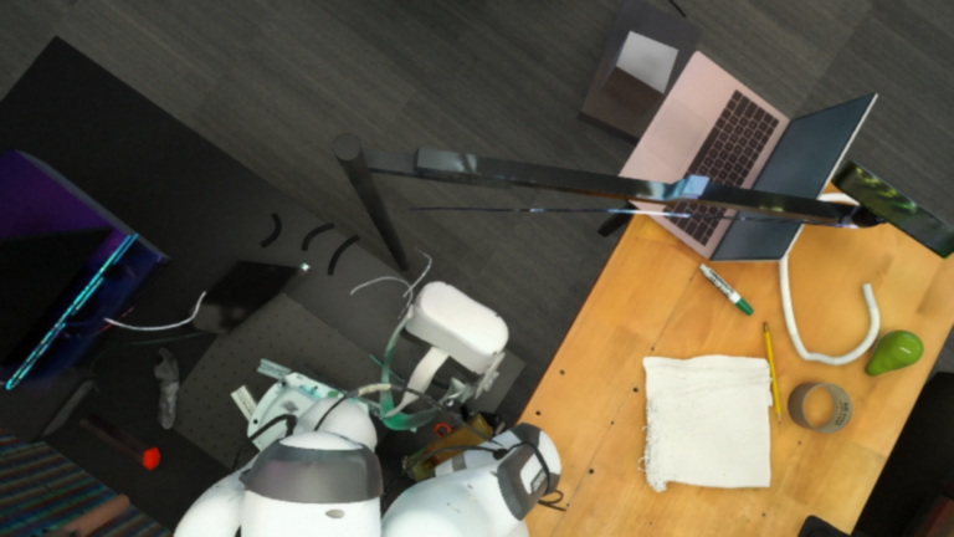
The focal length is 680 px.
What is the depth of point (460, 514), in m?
0.606
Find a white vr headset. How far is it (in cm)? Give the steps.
Location: (455, 337)
Opposite edges: (400, 323), (490, 377)
Apparent size = √((490 - 400)² + (377 - 323)²) = 105 px
Real size ≈ 17.4 cm
Depth = focal length × real size / apparent size = 680 × 17.4 / 105 = 112.7 cm
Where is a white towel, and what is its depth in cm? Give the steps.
Location: (719, 438)
Opposite edges: (707, 355), (707, 486)
Apparent size = 486 - 355 = 131 px
Real size ≈ 22.2 cm
Depth = focal length × real size / apparent size = 680 × 22.2 / 131 = 115.2 cm
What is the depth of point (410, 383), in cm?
111.1
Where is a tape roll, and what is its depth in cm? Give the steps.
Location: (837, 422)
Opposite edges: (817, 431), (822, 382)
Apparent size = √((822 - 817)² + (431 - 382)²) = 49 px
Real size ≈ 8.4 cm
Depth = focal length × real size / apparent size = 680 × 8.4 / 49 = 116.6 cm
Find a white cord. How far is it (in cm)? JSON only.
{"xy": [832, 362], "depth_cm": 119.0}
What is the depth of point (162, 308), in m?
1.259
